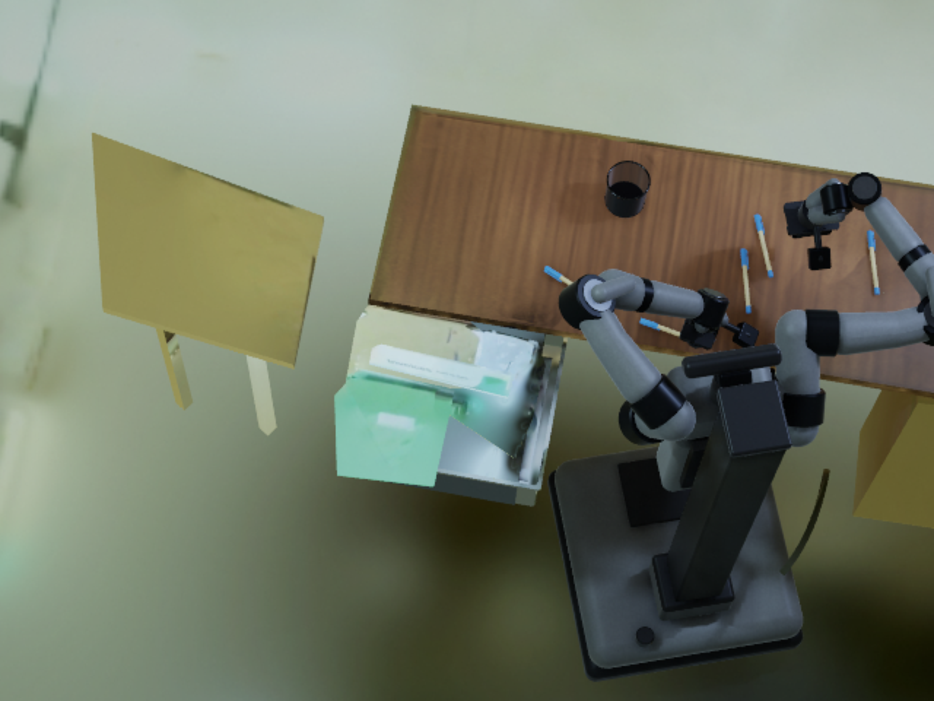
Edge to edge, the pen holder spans 0.3ft.
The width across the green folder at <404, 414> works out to 0.7ft.
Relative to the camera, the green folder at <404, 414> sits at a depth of 14.7ft.
